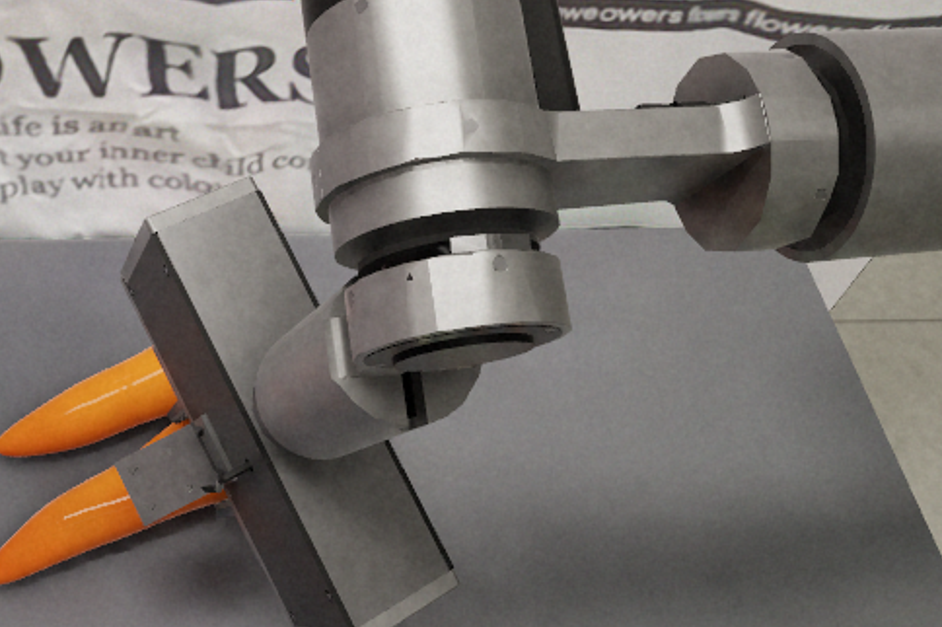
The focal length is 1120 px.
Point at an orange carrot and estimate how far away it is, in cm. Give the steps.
Location: (78, 423)
Opposite edges: (68, 387), (95, 441)
Size in the image = √((95 − 68)² + (441 − 387)²) = 60 px
True size ≈ 3.0 cm
Distance from the camera = focal length × true size ÷ size in the image = 1120 × 3.0 ÷ 60 = 56.0 cm
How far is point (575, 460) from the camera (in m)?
0.611
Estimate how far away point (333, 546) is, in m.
0.373
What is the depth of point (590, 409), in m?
0.633
